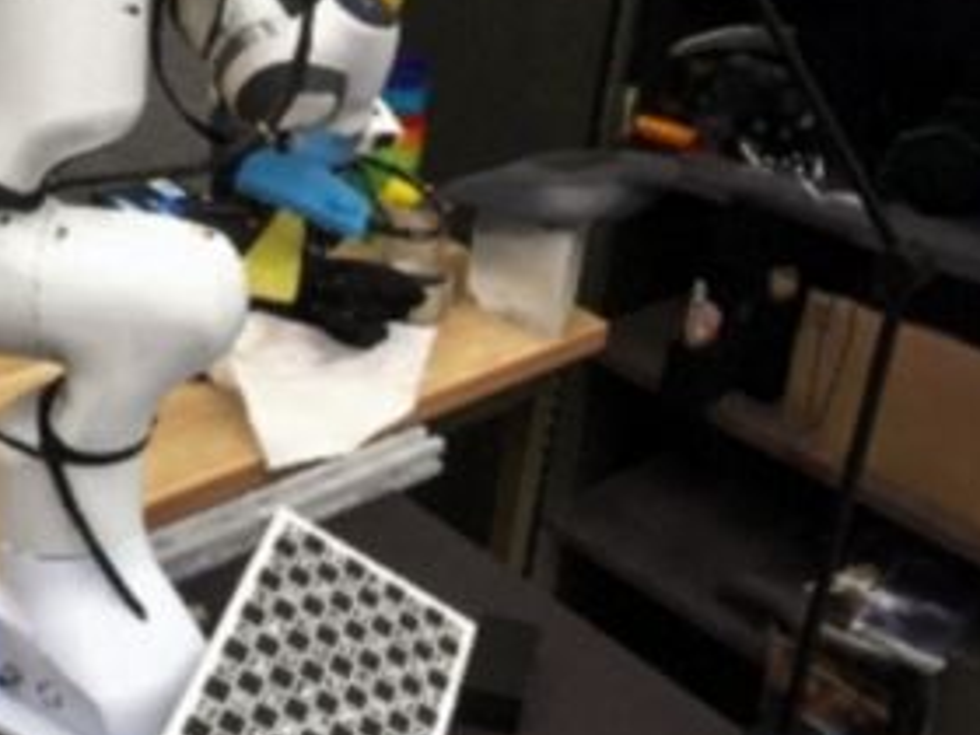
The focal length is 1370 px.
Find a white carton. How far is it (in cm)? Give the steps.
Pixel: (523, 264)
Edges: (469, 265), (577, 286)
Apparent span = sqrt((577 - 469)^2 + (286 - 265)^2) = 110 px
Physical span: about 14.9 cm
Distance = focal length * physical span / apparent span = 1370 * 14.9 / 110 = 185.6 cm
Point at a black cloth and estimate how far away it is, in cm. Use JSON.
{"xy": [337, 309], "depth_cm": 168.2}
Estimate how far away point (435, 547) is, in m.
1.355
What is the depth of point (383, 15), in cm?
130.0
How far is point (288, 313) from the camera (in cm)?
165.6
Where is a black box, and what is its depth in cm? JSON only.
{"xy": [484, 673], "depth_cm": 114.3}
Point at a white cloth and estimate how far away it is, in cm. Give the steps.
Pixel: (369, 393)
Edges: (224, 387), (412, 401)
Apparent span = sqrt((412 - 224)^2 + (401 - 387)^2) = 189 px
Physical span: about 20.8 cm
Distance = focal length * physical span / apparent span = 1370 * 20.8 / 189 = 150.8 cm
